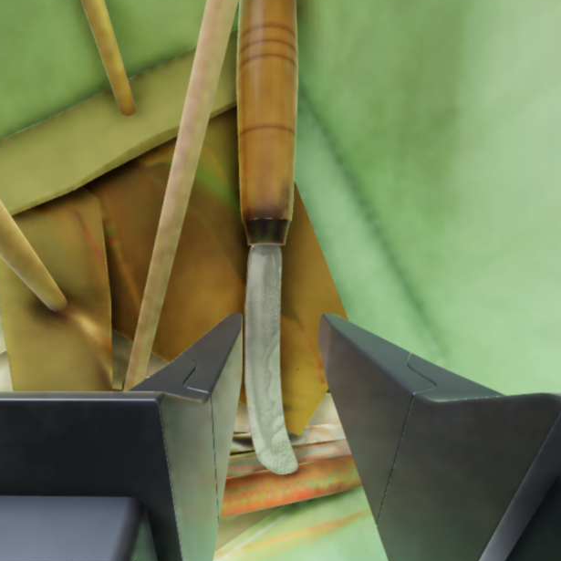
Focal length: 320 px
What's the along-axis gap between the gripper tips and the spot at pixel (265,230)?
3 cm
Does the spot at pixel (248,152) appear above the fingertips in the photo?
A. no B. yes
B
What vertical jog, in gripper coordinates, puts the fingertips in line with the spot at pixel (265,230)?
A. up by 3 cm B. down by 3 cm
A
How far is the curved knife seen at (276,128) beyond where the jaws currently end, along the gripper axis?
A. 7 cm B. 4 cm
B
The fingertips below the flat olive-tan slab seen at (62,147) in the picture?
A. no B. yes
B
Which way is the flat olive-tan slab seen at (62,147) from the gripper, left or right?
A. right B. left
B
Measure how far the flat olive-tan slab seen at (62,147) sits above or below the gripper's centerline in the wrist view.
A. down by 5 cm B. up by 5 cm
B
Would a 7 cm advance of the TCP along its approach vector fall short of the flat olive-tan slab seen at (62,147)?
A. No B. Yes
A
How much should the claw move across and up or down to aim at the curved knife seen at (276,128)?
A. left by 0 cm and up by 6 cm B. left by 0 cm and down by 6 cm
A
